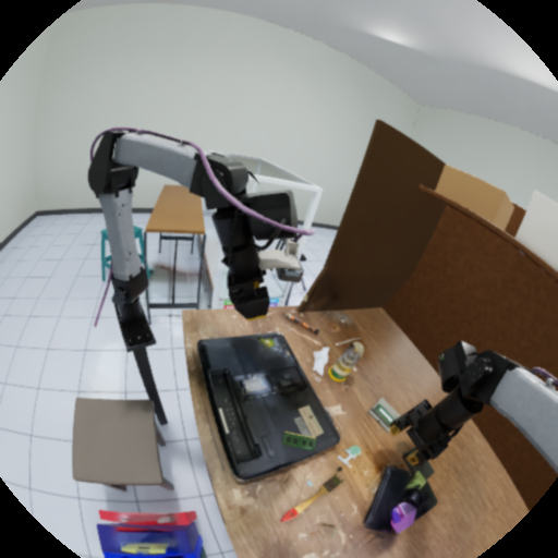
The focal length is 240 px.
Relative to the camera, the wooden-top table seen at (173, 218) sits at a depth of 1259 millimetres.
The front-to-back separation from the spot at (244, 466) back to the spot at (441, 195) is 181 millimetres.
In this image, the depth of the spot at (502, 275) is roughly 472 millimetres.
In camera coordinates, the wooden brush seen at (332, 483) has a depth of 333 millimetres.
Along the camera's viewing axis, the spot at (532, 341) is 365 millimetres out.
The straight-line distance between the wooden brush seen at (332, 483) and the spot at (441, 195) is 730 millimetres.
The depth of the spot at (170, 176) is 311 millimetres.
